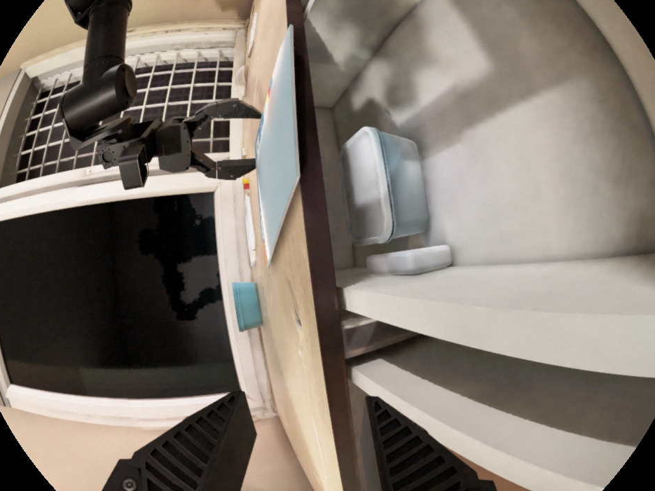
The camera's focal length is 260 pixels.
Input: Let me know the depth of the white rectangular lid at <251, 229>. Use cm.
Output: about 58.1 centimetres
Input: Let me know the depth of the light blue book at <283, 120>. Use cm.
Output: about 22.5 centimetres
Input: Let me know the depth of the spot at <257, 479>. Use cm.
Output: about 40.9 centimetres
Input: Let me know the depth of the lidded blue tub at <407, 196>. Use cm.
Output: about 27.3 centimetres
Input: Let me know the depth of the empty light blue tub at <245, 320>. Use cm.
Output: about 61.1 centimetres
